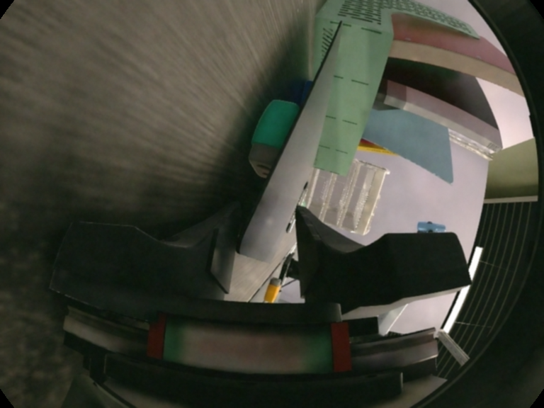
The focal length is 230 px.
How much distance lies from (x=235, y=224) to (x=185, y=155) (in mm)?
62

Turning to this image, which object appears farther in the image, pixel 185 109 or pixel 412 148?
pixel 412 148

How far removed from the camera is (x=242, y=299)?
0.271 metres

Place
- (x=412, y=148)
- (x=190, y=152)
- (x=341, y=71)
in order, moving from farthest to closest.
(x=412, y=148) > (x=341, y=71) > (x=190, y=152)

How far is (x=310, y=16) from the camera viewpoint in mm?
179

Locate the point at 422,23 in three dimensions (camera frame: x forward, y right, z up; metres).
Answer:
(0.239, 0.259, 0.312)

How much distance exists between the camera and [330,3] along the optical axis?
0.698ft

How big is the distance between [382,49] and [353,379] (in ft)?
0.946

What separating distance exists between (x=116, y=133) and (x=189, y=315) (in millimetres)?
52

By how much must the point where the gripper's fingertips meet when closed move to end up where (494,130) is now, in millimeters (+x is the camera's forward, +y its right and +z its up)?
(71, 349, 113)

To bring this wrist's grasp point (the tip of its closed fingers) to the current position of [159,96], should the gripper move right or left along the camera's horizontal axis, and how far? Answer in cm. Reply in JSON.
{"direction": "left", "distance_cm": 3.3}

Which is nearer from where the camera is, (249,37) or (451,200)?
(249,37)

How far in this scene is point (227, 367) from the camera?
26mm

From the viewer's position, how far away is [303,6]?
149mm

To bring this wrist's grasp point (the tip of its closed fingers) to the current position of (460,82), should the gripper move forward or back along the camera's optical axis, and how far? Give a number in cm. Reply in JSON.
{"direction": "forward", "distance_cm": 11.9}

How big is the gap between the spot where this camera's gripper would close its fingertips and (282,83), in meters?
0.102

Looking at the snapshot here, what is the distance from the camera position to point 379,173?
2.167ft

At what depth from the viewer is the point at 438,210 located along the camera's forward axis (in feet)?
2.941

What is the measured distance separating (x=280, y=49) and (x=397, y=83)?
0.706 feet

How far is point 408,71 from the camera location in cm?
27.2

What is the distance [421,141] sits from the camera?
1.253 feet

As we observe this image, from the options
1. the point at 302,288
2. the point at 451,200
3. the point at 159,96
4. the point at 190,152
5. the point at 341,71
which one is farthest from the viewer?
the point at 451,200

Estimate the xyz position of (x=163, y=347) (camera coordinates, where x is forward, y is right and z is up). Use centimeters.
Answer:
(2.7, -1.6, -2.2)

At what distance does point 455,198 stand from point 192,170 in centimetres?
123.3

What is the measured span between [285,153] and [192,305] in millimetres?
103

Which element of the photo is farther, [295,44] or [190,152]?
[295,44]

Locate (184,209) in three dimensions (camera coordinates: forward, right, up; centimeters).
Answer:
(9.7, -3.9, -0.2)
